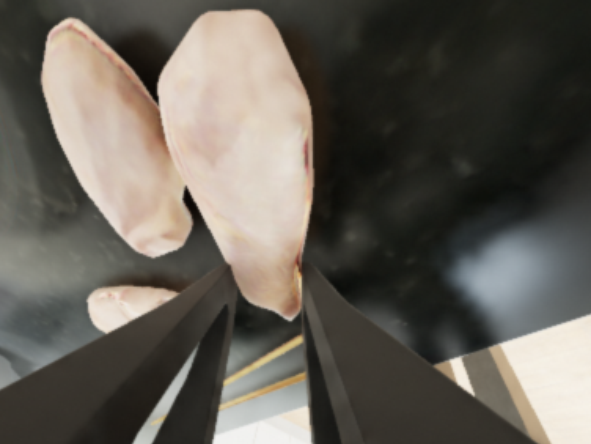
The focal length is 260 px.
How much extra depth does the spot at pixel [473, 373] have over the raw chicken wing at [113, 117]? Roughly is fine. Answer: The gap is 33 cm.
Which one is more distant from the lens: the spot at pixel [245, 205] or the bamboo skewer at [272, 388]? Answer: The bamboo skewer at [272, 388] is the more distant one.
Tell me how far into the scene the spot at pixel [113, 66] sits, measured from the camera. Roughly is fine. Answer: 7 cm from the camera.
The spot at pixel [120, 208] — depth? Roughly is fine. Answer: Around 9 cm.
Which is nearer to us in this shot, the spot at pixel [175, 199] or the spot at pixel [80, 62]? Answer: It looks like the spot at pixel [80, 62] is nearer.
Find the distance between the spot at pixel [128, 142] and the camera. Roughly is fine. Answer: Approximately 7 cm.
